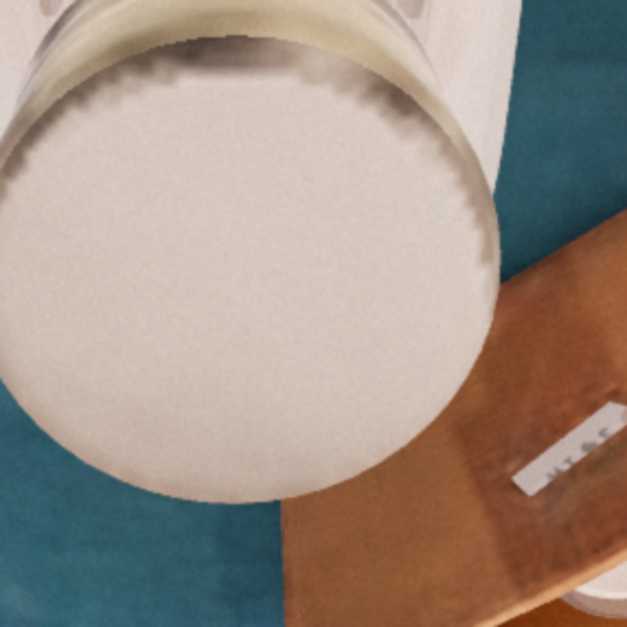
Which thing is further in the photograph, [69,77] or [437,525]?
[437,525]

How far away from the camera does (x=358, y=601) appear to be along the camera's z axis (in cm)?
33.2

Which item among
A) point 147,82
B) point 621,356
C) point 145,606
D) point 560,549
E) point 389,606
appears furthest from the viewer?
point 145,606

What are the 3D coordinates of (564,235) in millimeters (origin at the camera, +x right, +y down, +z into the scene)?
(88, -27, 412)

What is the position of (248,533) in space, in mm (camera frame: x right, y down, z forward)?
(-27, 91, 464)

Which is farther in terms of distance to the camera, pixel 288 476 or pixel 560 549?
pixel 560 549

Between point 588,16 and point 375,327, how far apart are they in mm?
334

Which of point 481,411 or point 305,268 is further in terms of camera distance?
point 481,411

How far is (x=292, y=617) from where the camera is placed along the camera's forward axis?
34.7 centimetres

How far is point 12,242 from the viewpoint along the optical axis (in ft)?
0.208

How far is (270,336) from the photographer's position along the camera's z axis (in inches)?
2.65

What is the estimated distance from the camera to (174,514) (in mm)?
456

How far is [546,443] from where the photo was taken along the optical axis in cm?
33.4

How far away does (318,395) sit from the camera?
6.9 cm

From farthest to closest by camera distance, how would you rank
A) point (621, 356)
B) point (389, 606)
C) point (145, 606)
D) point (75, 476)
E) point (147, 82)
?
point (145, 606), point (75, 476), point (621, 356), point (389, 606), point (147, 82)

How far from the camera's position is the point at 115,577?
0.470 meters

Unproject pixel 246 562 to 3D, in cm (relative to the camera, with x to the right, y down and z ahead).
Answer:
(-2.8, 10.4, 47.1)

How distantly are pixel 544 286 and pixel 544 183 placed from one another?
35 millimetres

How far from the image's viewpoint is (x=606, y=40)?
381 millimetres

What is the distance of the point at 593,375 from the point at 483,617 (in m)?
0.088

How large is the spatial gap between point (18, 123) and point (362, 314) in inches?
0.87

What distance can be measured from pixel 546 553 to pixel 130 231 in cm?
25.7
